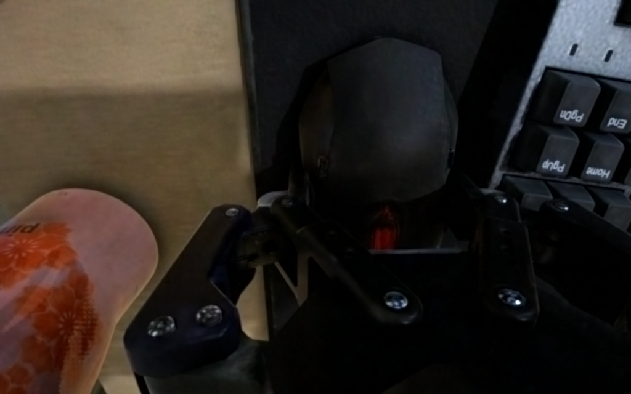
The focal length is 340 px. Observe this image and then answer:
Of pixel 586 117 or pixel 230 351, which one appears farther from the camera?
pixel 586 117

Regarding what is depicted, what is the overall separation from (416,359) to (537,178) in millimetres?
125

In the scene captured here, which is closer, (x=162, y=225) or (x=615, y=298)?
(x=615, y=298)

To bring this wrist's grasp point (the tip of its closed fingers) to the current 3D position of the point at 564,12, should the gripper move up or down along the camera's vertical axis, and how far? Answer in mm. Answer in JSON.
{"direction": "up", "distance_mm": 53}

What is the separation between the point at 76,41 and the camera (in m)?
0.142

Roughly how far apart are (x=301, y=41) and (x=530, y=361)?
0.134m

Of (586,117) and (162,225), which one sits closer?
(586,117)

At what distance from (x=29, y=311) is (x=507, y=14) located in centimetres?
20.1

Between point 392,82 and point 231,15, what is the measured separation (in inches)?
2.80

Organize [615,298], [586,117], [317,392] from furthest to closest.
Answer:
[586,117], [615,298], [317,392]

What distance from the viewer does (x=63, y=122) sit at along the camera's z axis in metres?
0.158

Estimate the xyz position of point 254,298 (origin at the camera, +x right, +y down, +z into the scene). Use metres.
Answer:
(-0.038, 0.064, 0.215)

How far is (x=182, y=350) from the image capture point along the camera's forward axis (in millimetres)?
70

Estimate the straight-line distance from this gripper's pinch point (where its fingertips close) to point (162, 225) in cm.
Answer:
11.3

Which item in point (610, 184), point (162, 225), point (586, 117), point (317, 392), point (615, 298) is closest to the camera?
point (317, 392)

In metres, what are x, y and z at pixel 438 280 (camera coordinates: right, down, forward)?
(0.032, 0.021, 0.089)

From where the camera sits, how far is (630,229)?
15.4cm

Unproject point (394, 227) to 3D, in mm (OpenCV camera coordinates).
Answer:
(34, 13, 147)

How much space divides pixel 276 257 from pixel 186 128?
0.265 ft

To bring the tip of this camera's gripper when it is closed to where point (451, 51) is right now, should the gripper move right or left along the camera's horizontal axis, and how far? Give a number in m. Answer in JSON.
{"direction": "right", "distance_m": 0.031}

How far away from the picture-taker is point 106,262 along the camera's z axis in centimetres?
14.1

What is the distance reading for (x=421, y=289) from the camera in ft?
0.282

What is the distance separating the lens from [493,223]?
0.101m

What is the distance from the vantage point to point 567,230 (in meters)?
0.111

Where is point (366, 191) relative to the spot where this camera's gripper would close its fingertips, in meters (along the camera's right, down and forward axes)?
(-0.006, 0.010, -0.036)

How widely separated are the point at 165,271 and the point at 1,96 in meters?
0.113

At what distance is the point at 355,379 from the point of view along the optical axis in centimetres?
6.5
